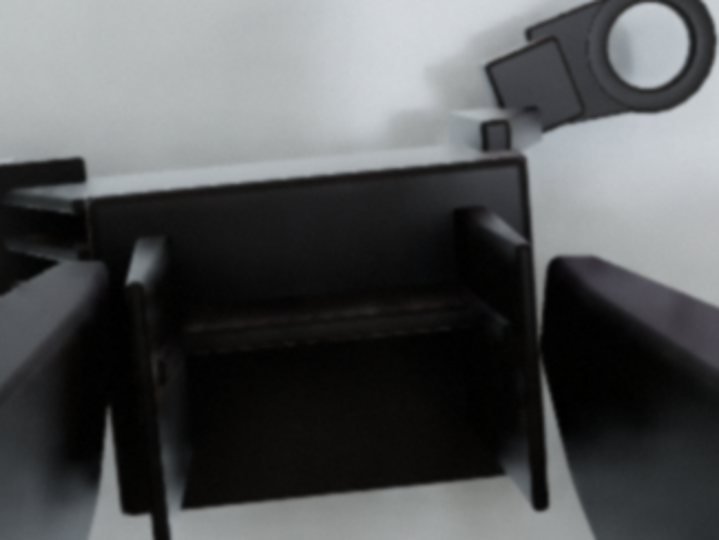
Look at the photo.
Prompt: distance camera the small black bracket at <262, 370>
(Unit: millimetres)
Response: 112 millimetres

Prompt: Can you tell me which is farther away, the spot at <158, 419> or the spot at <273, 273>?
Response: the spot at <273, 273>

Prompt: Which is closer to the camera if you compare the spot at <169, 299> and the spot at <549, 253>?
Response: the spot at <169, 299>

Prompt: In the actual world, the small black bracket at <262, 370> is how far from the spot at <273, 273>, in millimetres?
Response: 9 millimetres

